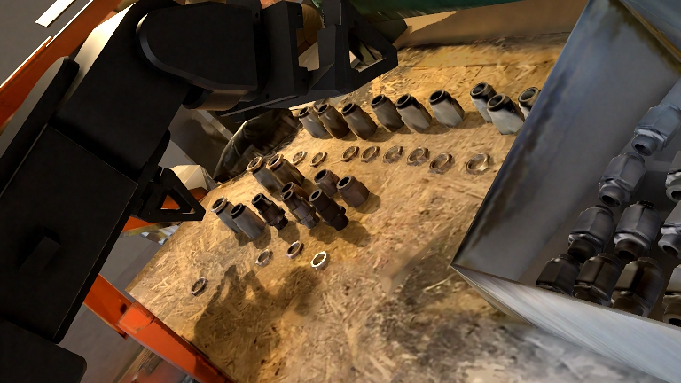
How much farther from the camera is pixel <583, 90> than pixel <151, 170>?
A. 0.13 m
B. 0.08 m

A

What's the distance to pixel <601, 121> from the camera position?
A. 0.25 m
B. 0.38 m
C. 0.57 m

C

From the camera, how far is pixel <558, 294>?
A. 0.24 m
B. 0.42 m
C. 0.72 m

B

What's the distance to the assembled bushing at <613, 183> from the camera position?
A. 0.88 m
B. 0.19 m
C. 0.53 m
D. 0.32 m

C

